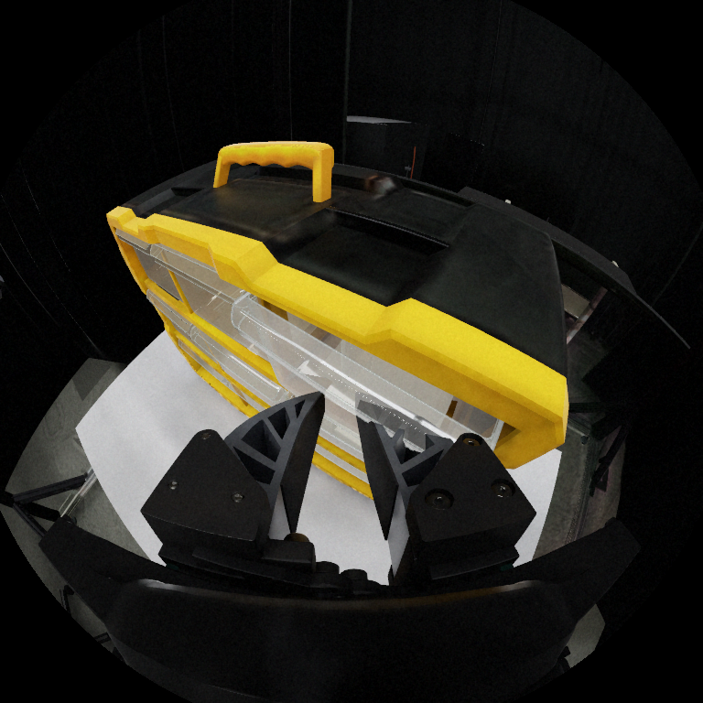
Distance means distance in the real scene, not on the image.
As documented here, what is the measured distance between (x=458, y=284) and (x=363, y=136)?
1.505 meters

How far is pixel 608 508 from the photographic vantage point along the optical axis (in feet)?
2.637

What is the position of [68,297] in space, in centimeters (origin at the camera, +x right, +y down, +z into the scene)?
(-156.6, -29.6, 84.2)

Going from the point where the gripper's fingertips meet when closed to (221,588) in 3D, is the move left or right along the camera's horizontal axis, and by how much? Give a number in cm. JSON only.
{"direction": "left", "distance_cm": 1.7}

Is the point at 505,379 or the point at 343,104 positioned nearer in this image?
the point at 505,379

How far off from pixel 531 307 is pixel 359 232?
0.087 meters

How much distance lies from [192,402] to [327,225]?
0.392 m

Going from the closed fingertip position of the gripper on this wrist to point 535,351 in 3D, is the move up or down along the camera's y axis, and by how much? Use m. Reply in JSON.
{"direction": "up", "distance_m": 0.031}

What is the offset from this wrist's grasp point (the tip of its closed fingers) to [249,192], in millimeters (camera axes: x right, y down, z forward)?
(-62, -137, 24)

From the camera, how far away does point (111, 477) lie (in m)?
0.281

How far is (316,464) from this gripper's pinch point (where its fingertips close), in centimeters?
23.3

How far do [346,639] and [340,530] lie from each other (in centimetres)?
34.6

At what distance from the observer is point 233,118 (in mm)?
969

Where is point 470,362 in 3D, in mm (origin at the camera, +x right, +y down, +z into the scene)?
(32, 3, 67)

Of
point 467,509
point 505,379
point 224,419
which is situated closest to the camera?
point 467,509

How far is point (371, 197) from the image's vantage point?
0.161 meters

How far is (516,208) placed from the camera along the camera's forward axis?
1086 millimetres

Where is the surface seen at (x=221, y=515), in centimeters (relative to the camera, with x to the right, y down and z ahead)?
(-2.4, 3.0, 3.8)

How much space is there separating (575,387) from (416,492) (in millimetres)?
1934

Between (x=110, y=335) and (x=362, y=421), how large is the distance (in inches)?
68.68

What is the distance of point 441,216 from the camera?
0.479 feet

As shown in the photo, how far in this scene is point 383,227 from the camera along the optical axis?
0.383ft

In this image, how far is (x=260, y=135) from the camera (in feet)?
3.833

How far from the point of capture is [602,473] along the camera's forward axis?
0.767 metres

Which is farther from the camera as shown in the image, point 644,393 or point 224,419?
point 644,393

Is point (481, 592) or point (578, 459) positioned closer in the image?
point (481, 592)

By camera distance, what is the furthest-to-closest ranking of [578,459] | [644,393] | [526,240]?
[578,459]
[644,393]
[526,240]
